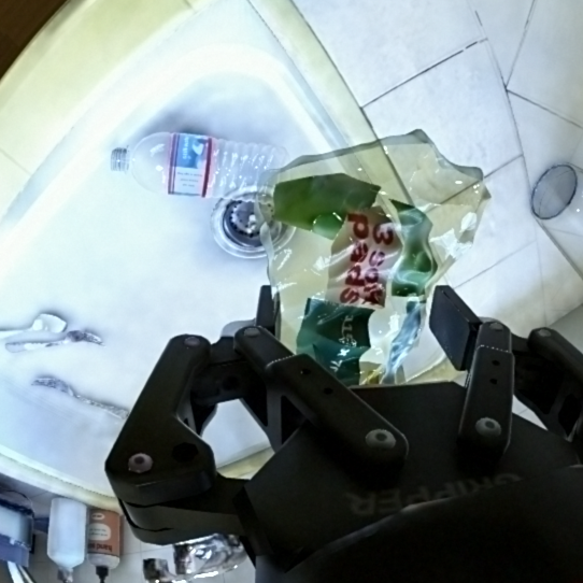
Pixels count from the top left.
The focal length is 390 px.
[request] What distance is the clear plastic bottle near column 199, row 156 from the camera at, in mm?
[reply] 352 mm
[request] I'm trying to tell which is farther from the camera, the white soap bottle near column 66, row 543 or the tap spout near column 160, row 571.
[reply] the white soap bottle
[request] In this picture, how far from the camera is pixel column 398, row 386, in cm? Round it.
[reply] 10 cm
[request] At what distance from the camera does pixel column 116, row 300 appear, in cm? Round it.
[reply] 53 cm
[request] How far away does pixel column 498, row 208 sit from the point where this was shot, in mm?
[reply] 302 mm
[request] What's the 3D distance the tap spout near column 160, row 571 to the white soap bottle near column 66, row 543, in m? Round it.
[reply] 0.42 m
